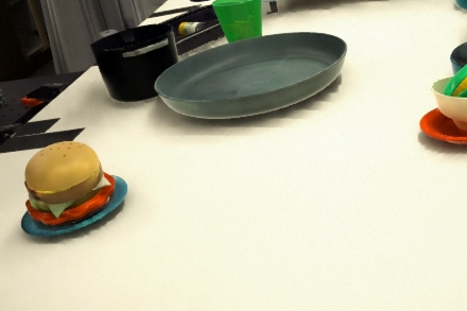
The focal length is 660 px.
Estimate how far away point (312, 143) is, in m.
0.67
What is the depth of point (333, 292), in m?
0.44
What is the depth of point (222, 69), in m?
0.94
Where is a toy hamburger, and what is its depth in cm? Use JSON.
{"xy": [69, 158], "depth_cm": 58.4}
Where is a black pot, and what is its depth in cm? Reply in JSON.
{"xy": [122, 54], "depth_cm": 86.1}
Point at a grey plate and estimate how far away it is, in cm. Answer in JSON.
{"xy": [314, 55], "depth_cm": 91.0}
